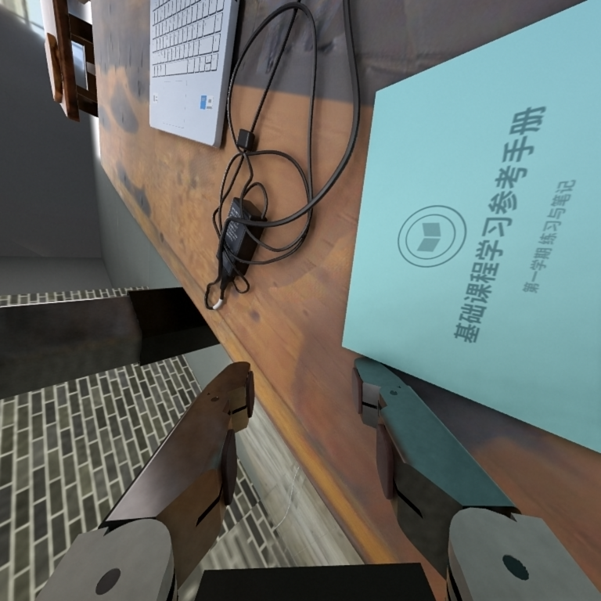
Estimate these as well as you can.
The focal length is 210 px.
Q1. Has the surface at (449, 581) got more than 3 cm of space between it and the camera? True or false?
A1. true

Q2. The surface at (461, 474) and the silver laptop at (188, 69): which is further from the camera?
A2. the silver laptop at (188, 69)

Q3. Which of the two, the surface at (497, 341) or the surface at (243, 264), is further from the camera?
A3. the surface at (243, 264)

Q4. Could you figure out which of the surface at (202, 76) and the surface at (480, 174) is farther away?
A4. the surface at (202, 76)

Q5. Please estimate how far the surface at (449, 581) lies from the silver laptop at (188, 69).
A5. 56 cm

